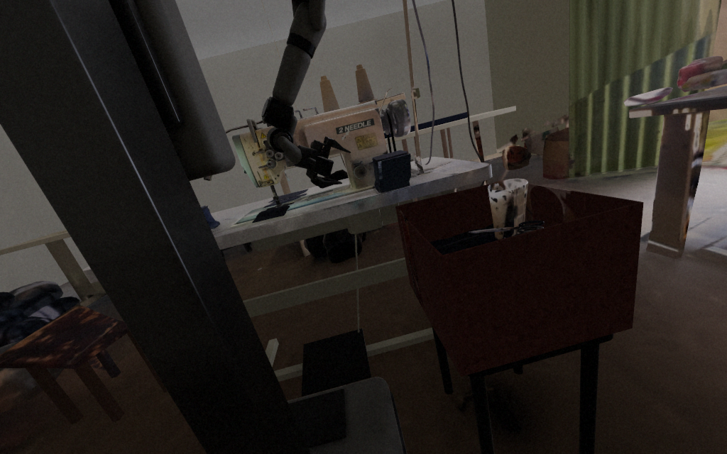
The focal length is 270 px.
**Question:** What's the distance to the sewing machine hand wheel at (397, 115) from the camera position (mm)?
**Answer:** About 818 mm.

**Question:** i need the depth for the reddish-brown box at (512, 310)
(Unit: mm)
**Answer:** About 493 mm.

**Question:** Let me know the depth of the surface at (199, 395). (Unit: mm)
**Answer:** About 385 mm.

**Question:** Where along the depth axis is the speckled cup at (514, 207), counting from the camera (mm)?
**Answer:** About 644 mm.

**Question:** How far do you reckon the reddish-brown box at (512, 310) is from the sewing machine hand wheel at (397, 115) (mm)?
**Answer:** About 616 mm.

**Question:** what depth is the surface at (594, 235) at
(Unit: mm)
**Answer:** About 465 mm.

**Question:** What is the direct line distance between the surface at (188, 92) and the speckled cup at (514, 207) (mm)?
**Answer:** About 687 mm.

**Question:** what is distance of the surface at (13, 58) to the camera
(Unit: mm)
**Answer:** About 252 mm.

